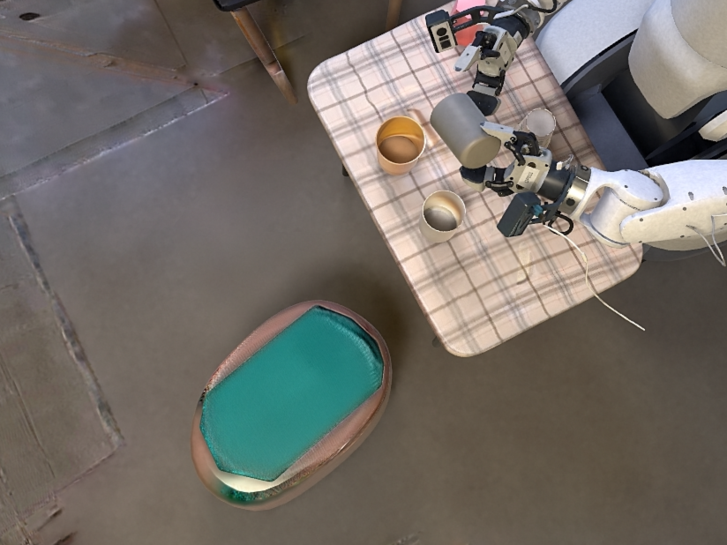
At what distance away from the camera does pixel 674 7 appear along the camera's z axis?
1418mm

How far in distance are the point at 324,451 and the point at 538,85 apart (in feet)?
2.556

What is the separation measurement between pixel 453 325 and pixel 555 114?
0.441 m

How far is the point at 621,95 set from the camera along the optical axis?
195.5 centimetres

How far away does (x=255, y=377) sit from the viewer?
1598 millimetres

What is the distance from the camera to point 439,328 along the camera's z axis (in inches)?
62.39

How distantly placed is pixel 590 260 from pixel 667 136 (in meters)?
0.463

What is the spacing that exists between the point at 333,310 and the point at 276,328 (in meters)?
0.109

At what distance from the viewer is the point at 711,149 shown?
1826mm

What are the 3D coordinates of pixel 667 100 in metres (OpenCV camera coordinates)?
(0.509, -0.289, 1.525)

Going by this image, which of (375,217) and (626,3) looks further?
(626,3)

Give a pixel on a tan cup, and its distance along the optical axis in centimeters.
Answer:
[392,144], 164.1 centimeters

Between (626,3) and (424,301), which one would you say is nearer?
(424,301)

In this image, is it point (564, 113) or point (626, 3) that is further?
point (626, 3)

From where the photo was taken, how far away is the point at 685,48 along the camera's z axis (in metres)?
1.424

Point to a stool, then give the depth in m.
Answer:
(269, 496), 1.578 m

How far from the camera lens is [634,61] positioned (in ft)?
5.141

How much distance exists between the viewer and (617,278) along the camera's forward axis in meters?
1.613

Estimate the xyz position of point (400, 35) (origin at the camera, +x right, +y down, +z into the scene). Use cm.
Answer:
(6.9, -44.5, 169.0)
